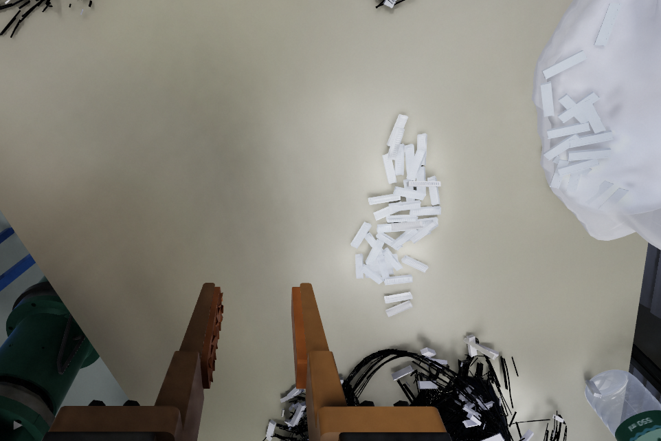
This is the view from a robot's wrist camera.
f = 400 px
Along the approach axis, how far is the surface at x=242, y=296 ahead of the jaws, in metres? Use a full sentence.
Answer:
The approach-axis offset between the TCP and the surface at x=242, y=296 is 0.249 meters.
Along the approach axis, how far is the surface at x=507, y=285 ahead of the jaws, in metres? Use a full sentence.
Answer:
The approach-axis offset between the TCP and the surface at x=507, y=285 is 0.248 meters.
Along the approach axis, how far is the surface at x=525, y=277 ahead of the jaws, in metres? Use a full sentence.
Answer:
The approach-axis offset between the TCP and the surface at x=525, y=277 is 0.248 meters.
quick check: the surface at x=242, y=296 left or right of the tool tip
Use a full sentence.
Answer:
To line up with the surface at x=242, y=296, the gripper must shift left.
